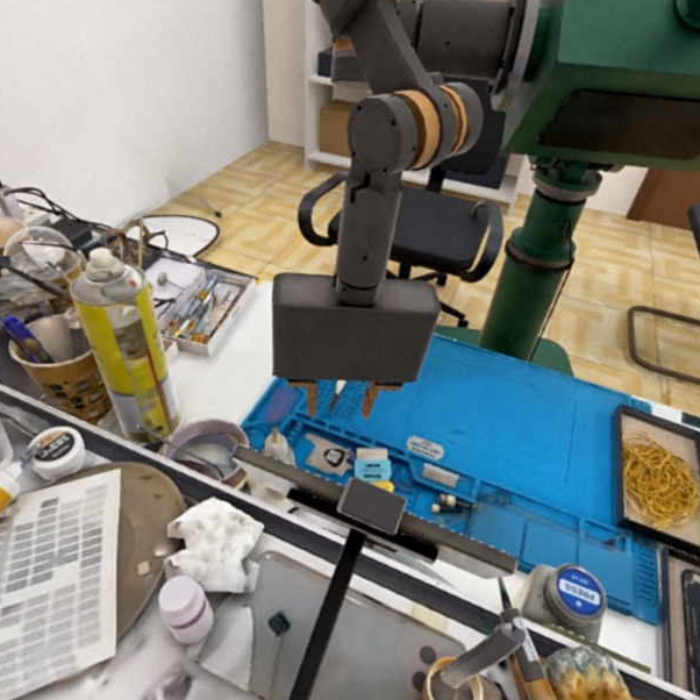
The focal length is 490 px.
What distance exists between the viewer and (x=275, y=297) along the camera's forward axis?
40.2 cm

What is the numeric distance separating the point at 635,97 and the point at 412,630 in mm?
662

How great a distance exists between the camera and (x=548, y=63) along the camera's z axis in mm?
609

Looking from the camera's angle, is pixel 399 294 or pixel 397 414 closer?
pixel 399 294

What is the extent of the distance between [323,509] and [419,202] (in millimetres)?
1675

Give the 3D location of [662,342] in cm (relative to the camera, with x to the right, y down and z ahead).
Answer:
(123.8, -3.0, 194.8)

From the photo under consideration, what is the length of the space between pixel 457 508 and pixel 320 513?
0.287 m

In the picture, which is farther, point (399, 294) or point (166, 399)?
point (166, 399)

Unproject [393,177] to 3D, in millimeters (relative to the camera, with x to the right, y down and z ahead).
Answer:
(30, -119, 337)

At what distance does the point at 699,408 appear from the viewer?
168.8 cm

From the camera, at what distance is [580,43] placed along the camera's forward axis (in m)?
0.573

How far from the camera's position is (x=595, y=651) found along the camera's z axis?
0.317 m

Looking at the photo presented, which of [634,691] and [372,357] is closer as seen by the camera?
[634,691]

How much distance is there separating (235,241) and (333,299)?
2030 mm

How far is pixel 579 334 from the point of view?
195.2 cm

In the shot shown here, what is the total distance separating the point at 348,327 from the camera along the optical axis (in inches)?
16.31

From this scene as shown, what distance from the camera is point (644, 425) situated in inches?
24.18
